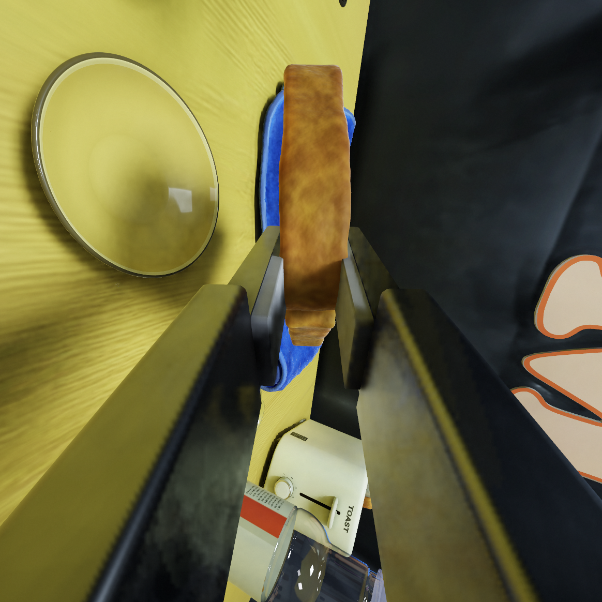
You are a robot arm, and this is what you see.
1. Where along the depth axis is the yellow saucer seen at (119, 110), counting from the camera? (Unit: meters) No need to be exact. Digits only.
0.12
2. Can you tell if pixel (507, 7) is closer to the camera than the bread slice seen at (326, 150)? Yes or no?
no
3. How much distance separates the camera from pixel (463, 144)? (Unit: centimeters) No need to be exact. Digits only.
41
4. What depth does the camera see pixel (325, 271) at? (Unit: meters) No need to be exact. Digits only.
0.06
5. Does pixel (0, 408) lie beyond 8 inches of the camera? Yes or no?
no
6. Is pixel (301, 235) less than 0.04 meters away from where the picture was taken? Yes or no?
no
